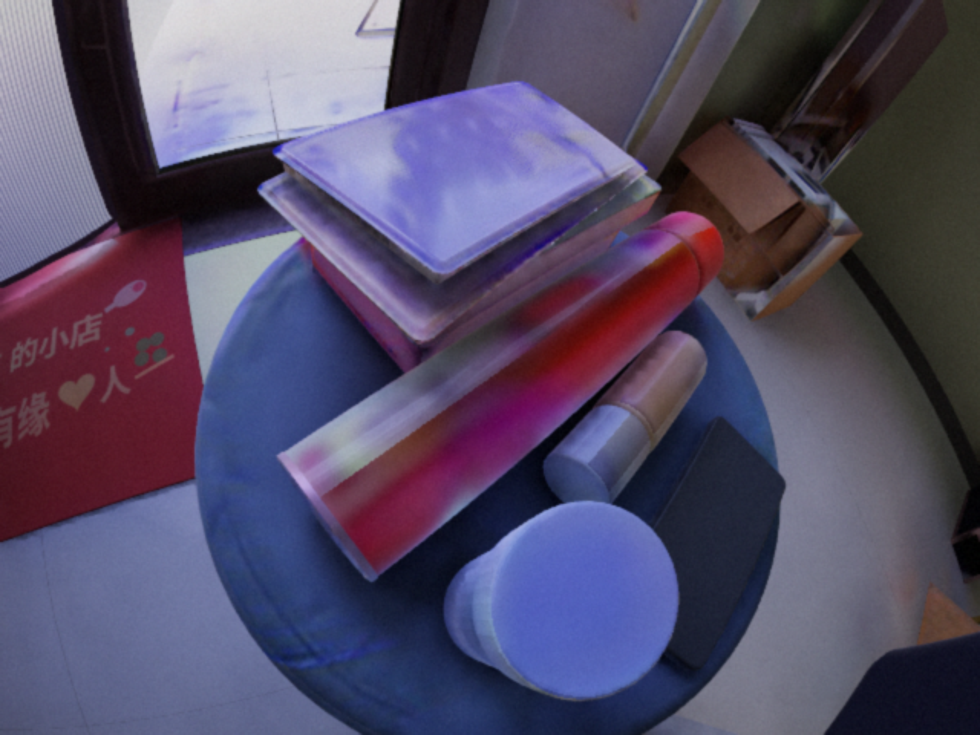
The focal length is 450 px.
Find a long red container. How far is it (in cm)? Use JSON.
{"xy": [461, 434], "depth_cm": 14.3}
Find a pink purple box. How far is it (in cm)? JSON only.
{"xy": [426, 313], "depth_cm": 14.4}
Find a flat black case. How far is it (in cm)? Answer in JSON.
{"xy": [726, 536], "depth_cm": 19.3}
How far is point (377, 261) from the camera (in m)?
0.15
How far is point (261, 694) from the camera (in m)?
0.44
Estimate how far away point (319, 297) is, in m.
0.22
